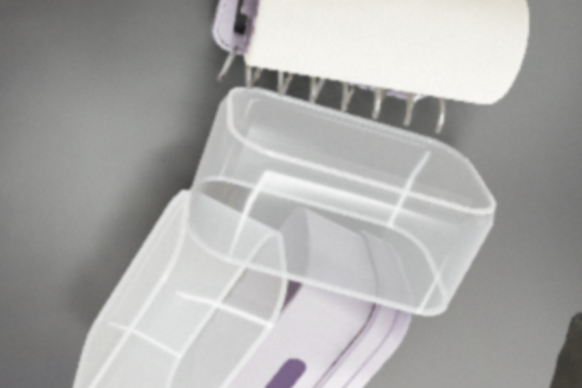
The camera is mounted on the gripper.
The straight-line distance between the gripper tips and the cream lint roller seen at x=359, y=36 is 91 mm.
